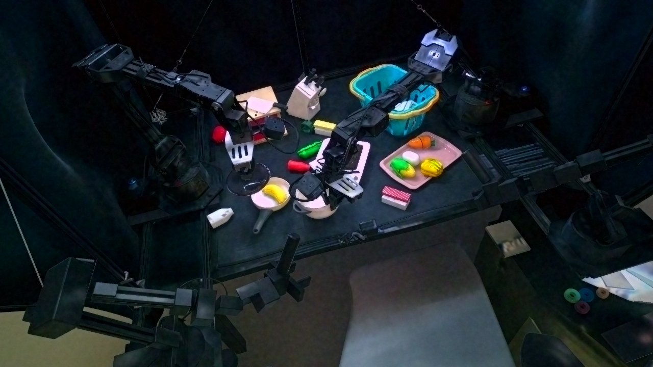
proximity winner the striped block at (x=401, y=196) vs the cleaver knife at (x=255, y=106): The striped block.
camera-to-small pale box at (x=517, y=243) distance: 1.166 m.
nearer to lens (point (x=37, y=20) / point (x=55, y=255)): Point (x=55, y=255).
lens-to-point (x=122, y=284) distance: 0.862 m.
